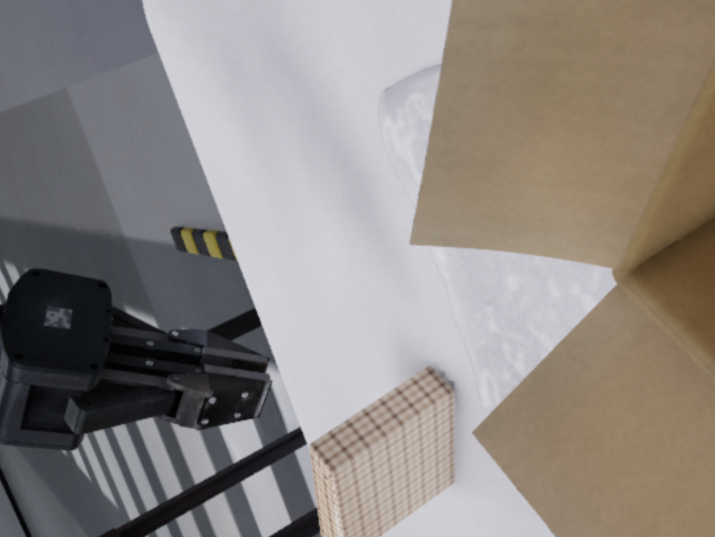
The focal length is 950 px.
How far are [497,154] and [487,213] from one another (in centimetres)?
2.5

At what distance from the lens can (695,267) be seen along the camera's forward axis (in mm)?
290

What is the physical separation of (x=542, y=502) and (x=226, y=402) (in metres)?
0.261

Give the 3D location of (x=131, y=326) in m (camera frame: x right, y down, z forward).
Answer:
(-0.124, 0.031, 0.539)

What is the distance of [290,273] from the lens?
32.21 inches

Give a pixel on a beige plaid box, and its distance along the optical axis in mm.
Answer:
[407, 462], 652 mm

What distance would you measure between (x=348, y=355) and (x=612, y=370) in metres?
0.510

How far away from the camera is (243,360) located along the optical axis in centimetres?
53.7

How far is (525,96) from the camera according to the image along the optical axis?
9.19 inches

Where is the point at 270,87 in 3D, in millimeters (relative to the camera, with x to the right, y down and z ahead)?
(-62, -132, 695)

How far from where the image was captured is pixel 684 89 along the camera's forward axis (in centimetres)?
23.0

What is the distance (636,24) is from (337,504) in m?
0.468

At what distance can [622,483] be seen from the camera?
0.278m

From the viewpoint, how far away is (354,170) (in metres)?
0.638

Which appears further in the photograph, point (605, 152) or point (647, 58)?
point (605, 152)

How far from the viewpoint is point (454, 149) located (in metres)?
0.247
